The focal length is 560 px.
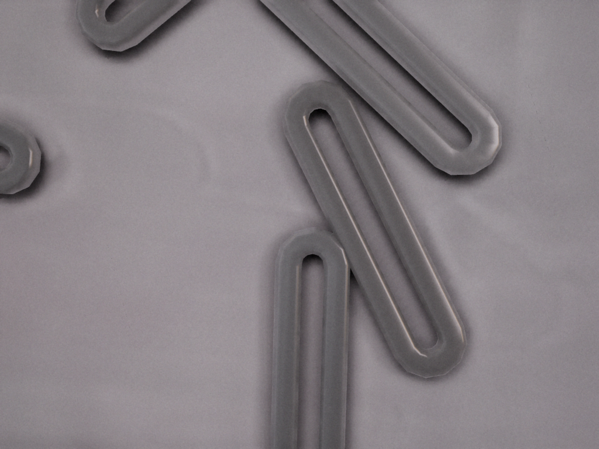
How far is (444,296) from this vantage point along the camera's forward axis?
4.06 inches

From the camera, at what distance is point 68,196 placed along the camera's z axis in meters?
0.111

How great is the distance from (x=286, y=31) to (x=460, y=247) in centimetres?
5.3

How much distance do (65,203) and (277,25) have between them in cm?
5.4

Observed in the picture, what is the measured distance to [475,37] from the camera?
10.5 centimetres

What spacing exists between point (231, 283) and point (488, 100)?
6.0 centimetres

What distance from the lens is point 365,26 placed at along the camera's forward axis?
0.102 m

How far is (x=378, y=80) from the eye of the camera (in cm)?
10.2

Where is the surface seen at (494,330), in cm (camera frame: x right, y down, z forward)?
(3.7, 2.0, 10.7)

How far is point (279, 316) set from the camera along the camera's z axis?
0.345 ft

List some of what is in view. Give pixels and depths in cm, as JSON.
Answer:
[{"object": "grey oval link", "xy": [332, 359], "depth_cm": 10.5}]

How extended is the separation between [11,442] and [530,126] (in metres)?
0.120

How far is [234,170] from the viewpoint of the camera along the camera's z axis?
0.356ft

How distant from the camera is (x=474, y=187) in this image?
106 mm

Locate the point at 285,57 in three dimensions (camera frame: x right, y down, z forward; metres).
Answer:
(-0.003, -0.032, 0.107)
